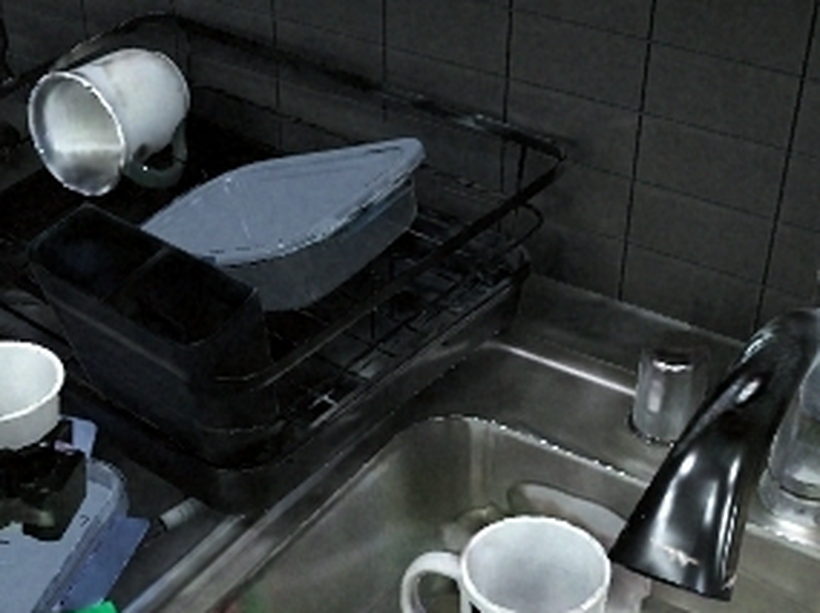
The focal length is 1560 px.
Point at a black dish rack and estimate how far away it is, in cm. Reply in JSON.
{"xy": [329, 352], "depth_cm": 104.2}
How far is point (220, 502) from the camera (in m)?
0.931
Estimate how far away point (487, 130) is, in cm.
102.8
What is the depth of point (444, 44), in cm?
105.5
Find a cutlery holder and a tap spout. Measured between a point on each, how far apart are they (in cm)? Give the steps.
Cutlery holder: pixel (122, 346), depth ≈ 89.1 cm
Tap spout: pixel (680, 528), depth ≈ 66.7 cm
Difference across the image ≈ 27.3 cm
Depth difference = 89.1 - 66.7 = 22.4 cm
Total distance = √(difference across the image² + depth difference²) = √(27.3² + 22.4²) = 35.3 cm
